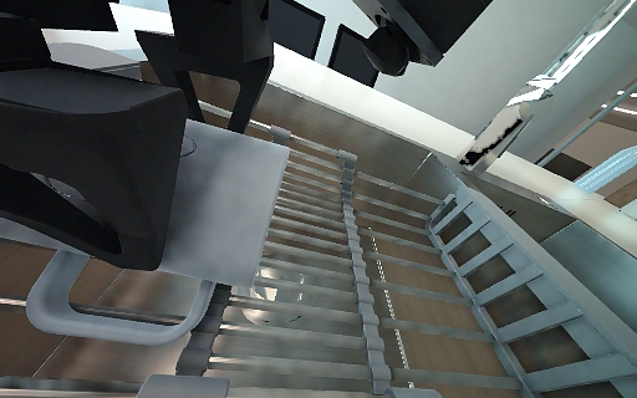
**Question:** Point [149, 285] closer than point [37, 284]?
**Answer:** No

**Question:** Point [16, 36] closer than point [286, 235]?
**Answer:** Yes

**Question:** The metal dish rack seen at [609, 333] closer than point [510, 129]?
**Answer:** Yes

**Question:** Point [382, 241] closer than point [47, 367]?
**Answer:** No

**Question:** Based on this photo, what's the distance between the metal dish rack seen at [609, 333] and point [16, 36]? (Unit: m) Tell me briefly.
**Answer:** Looks like 0.264 m.

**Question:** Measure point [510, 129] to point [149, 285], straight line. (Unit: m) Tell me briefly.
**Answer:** About 0.533 m.

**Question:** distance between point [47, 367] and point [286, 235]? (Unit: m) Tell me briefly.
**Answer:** Roughly 0.227 m in a straight line.

